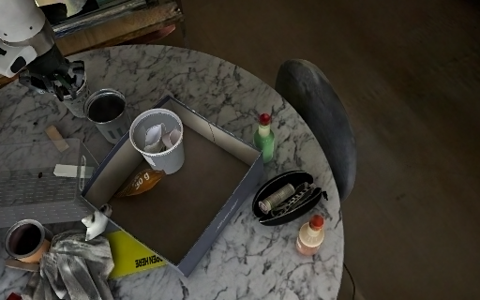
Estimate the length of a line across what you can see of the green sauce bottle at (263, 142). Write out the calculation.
Actual size ~ 4.6 cm
Endpoints: (253, 141), (273, 143)
Size in pixels = sqrt((273 - 253)**2 + (143 - 141)**2) = 20 px
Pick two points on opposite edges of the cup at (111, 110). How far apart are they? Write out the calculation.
Actual size ~ 9.4 cm
Endpoints: (96, 125), (125, 98)
Size in pixels = sqrt((125 - 96)**2 + (125 - 98)**2) = 40 px
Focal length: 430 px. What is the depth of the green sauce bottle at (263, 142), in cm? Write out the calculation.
Distance = focal length * actual size / size in pixels = 430 * 4.6 / 20 = 98.9 cm
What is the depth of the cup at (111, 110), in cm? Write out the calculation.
Distance = focal length * actual size / size in pixels = 430 * 9.4 / 40 = 101.0 cm
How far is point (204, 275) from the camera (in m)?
0.936
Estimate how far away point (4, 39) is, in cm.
75.2
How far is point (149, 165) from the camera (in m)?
1.058
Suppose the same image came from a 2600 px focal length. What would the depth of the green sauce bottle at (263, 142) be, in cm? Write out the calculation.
Distance = focal length * actual size / size in pixels = 2600 * 4.6 / 20 = 598.0 cm
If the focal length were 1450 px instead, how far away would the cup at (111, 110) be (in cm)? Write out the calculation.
Distance = focal length * actual size / size in pixels = 1450 * 9.4 / 40 = 340.8 cm
